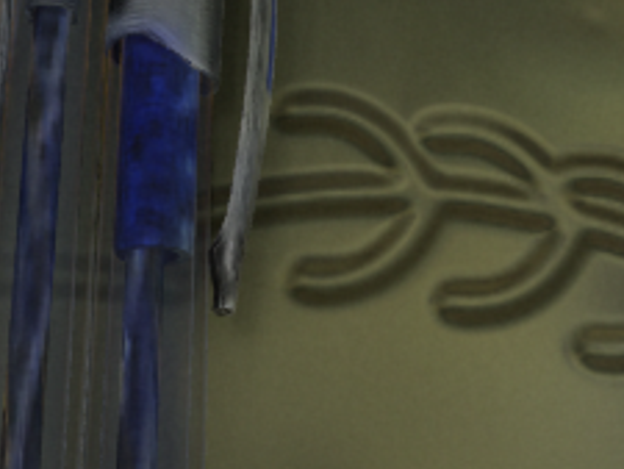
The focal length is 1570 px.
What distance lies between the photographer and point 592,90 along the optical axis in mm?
137

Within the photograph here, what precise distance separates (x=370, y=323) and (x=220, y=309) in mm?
14

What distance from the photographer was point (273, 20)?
0.436 ft

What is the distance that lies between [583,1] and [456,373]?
36 millimetres

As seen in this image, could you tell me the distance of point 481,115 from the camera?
0.137 m

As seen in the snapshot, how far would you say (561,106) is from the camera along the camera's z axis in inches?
5.39

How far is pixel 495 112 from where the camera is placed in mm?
137

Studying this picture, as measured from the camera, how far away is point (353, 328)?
131 millimetres

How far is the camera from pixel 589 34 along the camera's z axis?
0.139 m

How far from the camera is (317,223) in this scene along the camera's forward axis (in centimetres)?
13.4

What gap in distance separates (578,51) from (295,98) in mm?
26

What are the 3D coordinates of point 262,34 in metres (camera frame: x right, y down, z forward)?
(-0.004, -0.017, 0.130)

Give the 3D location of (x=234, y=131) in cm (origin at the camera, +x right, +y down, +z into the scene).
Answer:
(-0.7, -0.9, 13.7)

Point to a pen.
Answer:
[145,76]
